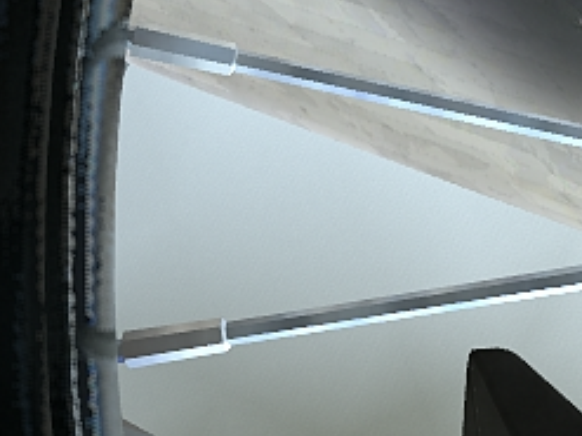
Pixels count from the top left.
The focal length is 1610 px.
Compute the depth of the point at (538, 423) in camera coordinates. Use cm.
roughly 9.7 cm

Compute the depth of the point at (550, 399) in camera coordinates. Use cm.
roughly 10.1 cm

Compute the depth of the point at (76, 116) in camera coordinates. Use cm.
roughly 15.7 cm

